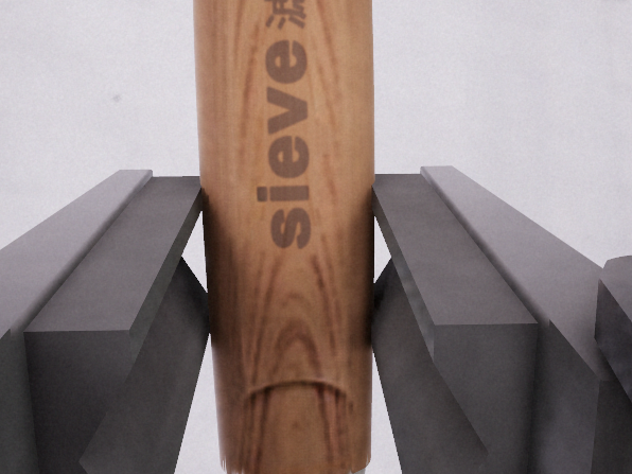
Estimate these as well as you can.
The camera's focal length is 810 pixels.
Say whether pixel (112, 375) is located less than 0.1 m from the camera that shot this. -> yep
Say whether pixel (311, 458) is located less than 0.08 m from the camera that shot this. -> nope
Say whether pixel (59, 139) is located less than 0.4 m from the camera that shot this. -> yep
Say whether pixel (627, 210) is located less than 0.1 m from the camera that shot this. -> nope
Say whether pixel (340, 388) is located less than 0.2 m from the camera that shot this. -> yep
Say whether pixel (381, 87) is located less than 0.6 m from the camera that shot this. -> yep
